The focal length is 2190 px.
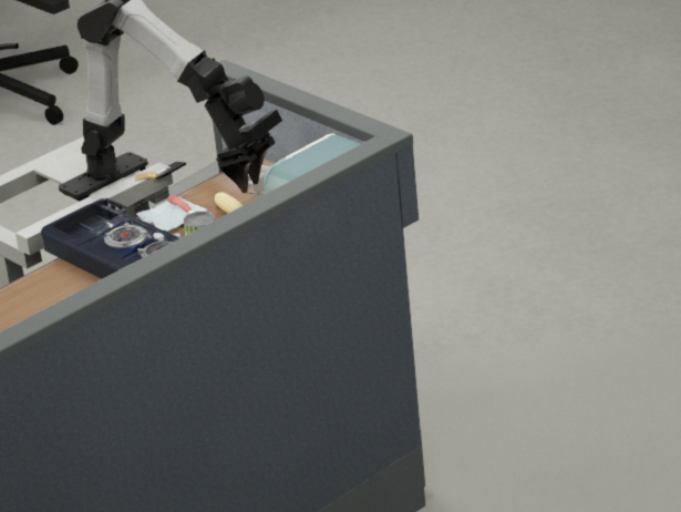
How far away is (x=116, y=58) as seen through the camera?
453.9 centimetres

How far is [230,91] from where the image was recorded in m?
4.392

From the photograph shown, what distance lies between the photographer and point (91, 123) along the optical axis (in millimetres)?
4600

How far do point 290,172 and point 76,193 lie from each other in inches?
21.61

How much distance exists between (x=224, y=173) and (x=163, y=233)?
13.77 inches

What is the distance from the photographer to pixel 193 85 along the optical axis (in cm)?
440.5

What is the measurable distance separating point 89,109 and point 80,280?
441 millimetres

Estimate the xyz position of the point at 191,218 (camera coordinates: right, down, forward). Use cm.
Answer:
(-30.2, -7.5, 442.2)

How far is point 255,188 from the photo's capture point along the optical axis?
14.985 ft

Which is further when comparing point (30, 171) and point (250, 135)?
point (30, 171)

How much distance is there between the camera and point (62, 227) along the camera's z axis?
4473 mm

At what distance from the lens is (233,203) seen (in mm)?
4499

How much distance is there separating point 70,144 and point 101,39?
465 mm

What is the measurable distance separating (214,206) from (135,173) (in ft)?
0.822

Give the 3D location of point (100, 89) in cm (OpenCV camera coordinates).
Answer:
(-50.0, -34.7, 455.3)

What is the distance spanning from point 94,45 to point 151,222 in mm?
385

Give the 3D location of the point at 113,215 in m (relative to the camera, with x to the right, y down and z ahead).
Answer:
(-0.466, -0.083, 4.489)

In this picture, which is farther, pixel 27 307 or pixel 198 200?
pixel 198 200

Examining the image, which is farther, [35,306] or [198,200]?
[198,200]

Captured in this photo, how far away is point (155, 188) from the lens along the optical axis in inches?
185.45

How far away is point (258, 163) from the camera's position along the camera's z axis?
449.9 centimetres
